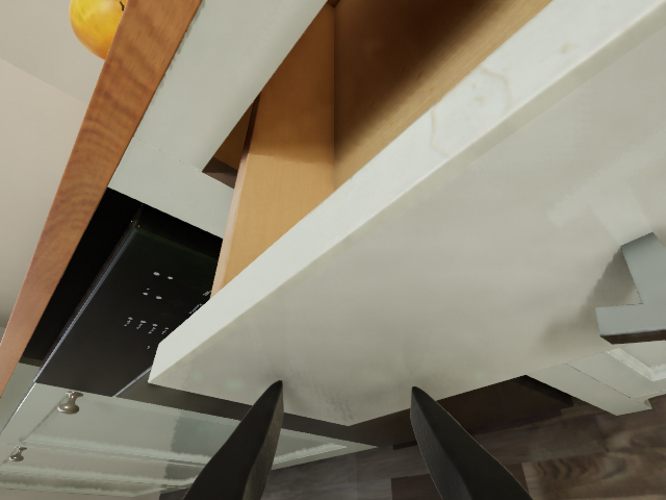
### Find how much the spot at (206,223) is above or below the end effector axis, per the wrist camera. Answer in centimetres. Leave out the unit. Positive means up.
5.3

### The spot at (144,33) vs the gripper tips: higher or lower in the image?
higher

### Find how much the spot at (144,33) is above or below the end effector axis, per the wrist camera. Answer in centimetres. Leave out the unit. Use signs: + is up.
16.4

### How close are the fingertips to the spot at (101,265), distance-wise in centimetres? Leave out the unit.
34.4

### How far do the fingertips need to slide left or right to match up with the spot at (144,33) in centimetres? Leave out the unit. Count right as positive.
-10.1

